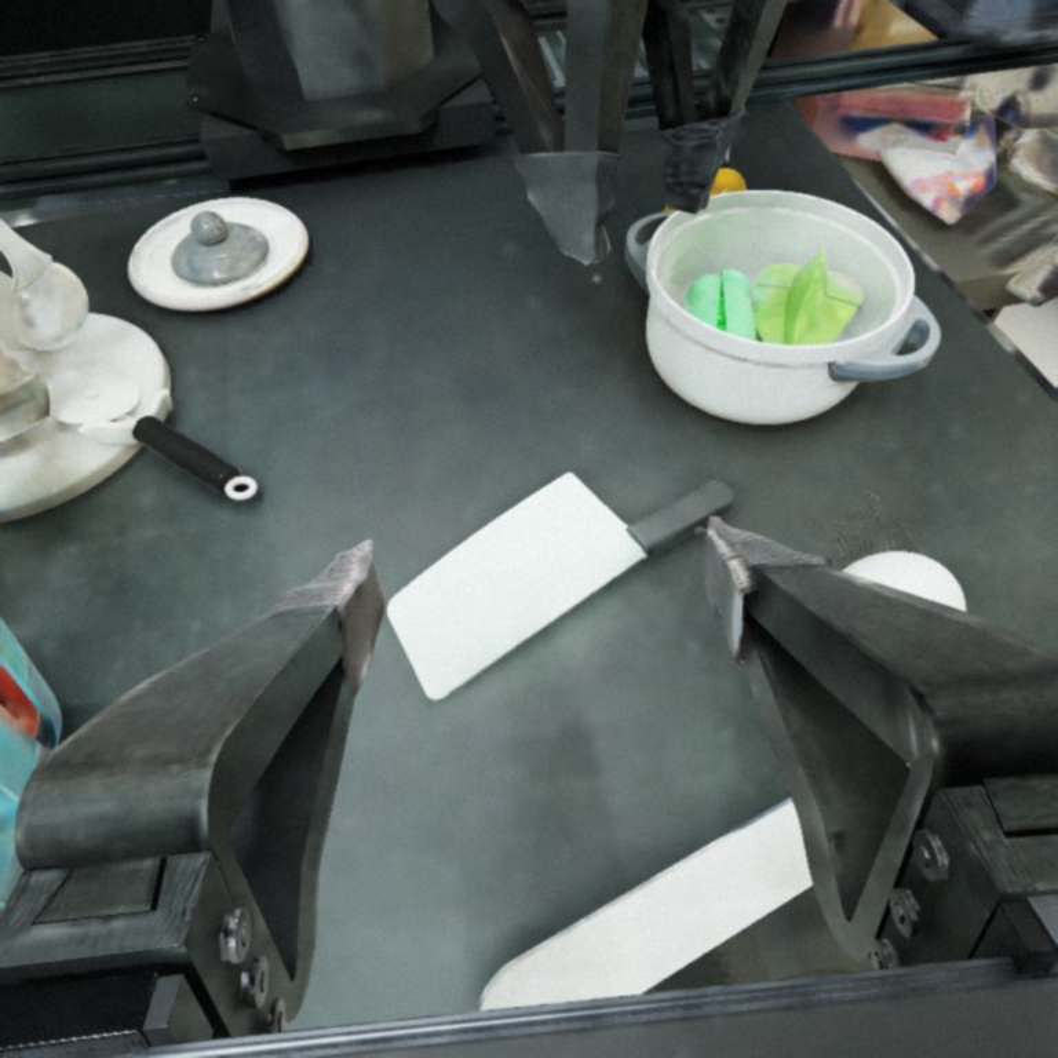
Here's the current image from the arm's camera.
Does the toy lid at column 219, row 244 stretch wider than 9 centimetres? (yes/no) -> no
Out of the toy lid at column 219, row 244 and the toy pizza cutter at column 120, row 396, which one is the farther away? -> the toy lid
